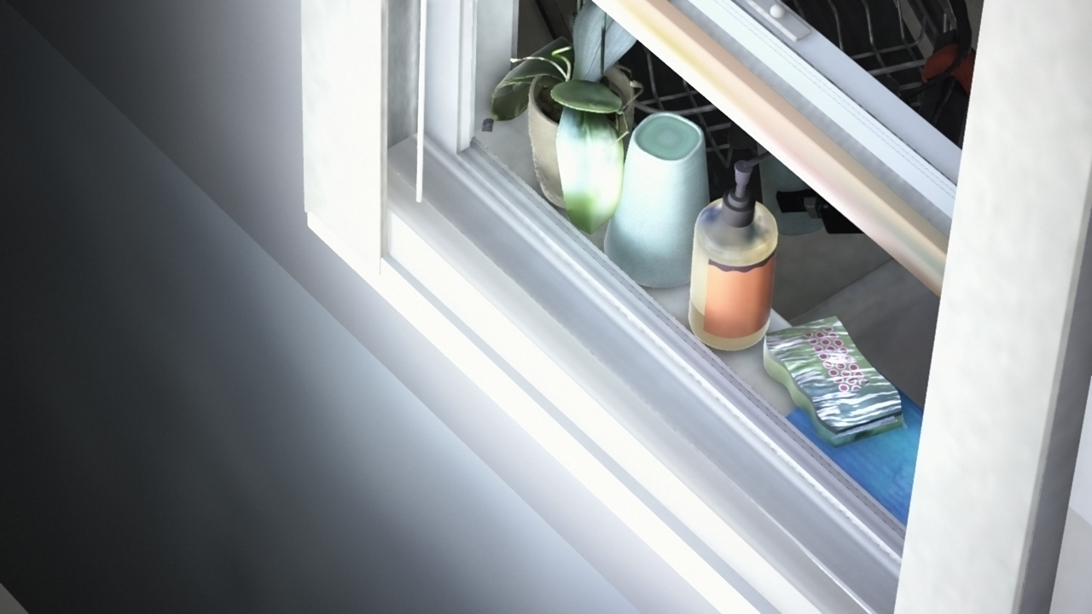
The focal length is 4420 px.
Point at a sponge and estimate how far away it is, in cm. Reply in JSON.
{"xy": [862, 410], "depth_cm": 345.0}
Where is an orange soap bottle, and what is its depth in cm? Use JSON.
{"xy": [733, 297], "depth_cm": 347.0}
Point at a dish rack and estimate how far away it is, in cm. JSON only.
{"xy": [931, 22], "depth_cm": 403.8}
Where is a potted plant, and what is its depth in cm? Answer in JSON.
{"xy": [580, 79], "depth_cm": 354.6}
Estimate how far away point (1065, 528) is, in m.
2.999
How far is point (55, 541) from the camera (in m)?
4.627
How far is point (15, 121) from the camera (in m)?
4.167
